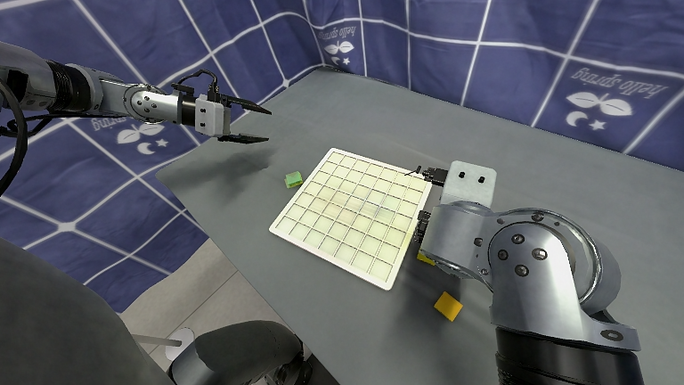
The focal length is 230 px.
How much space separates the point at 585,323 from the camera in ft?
0.337

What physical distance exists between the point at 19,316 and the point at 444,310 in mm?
354

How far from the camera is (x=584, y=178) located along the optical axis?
41.1cm

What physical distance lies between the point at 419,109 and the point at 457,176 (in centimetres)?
37.4

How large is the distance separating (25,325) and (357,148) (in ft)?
1.585

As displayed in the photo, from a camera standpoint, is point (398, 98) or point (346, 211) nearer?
point (346, 211)

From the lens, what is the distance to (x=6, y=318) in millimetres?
72

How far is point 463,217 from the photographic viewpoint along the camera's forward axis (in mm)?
163

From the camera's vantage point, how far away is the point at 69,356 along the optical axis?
0.262 ft

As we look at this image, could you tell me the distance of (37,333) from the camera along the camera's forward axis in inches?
3.01

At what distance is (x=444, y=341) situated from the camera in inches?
11.40

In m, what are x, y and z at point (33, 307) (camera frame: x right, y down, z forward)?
(-0.110, 0.041, 0.082)

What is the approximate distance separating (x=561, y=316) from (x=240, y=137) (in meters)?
0.455

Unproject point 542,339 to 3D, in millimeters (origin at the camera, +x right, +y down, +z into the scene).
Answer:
(96, 70, 110)

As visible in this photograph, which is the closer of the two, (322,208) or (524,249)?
(524,249)

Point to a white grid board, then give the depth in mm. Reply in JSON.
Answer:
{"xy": [375, 210], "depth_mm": 410}

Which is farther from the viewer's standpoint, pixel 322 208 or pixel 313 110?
pixel 313 110

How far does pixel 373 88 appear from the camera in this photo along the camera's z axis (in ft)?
2.156
